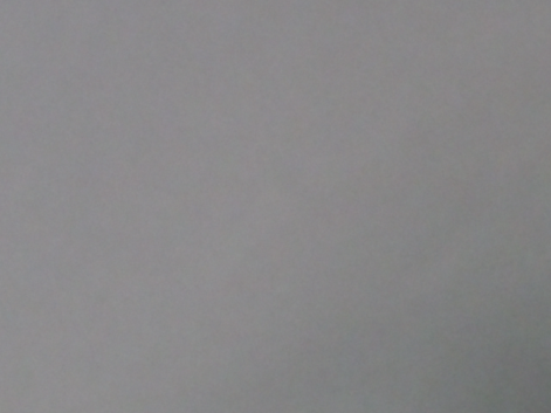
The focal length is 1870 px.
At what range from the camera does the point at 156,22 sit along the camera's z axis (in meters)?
0.423

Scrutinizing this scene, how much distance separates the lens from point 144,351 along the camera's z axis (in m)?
0.489

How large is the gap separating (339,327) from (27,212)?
5.39 inches

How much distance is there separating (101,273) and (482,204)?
139 mm

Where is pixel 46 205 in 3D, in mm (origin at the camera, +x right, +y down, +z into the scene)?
(-53, 0, 434)

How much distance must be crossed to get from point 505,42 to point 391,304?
0.087 meters

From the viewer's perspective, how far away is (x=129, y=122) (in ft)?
1.430

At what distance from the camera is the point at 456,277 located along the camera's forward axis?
564 mm

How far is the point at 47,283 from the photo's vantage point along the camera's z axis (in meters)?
0.449

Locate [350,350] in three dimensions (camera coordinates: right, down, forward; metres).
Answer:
(0.022, 0.042, 0.550)

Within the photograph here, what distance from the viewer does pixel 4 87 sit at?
405 millimetres

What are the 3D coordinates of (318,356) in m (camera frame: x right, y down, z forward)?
(0.013, 0.043, 0.542)

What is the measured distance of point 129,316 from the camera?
0.476m

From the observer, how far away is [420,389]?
588 mm

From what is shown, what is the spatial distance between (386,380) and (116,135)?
0.170 m

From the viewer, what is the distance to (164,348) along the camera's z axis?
0.493 m
